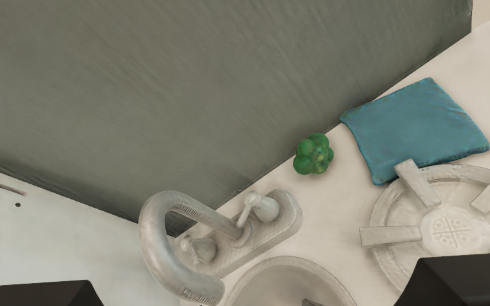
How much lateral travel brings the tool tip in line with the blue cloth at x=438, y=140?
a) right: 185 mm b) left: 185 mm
a) right: 185 mm
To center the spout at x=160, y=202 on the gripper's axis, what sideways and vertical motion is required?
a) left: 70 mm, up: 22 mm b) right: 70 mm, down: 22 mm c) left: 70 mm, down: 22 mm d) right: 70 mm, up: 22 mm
a) left: 70 mm, up: 22 mm
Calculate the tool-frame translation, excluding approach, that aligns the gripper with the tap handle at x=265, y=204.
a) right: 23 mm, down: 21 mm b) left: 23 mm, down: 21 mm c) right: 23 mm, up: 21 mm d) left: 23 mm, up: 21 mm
a) right: 23 mm, down: 21 mm
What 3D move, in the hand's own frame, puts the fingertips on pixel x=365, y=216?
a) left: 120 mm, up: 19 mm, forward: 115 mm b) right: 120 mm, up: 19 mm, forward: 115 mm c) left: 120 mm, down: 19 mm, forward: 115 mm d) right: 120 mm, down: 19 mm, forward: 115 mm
d) right: 120 mm, down: 19 mm, forward: 115 mm
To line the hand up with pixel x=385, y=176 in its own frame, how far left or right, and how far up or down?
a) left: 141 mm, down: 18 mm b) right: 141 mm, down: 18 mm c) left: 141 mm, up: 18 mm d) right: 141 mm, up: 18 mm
d) right: 141 mm, up: 18 mm
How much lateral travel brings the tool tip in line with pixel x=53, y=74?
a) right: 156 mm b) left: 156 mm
b) left: 156 mm
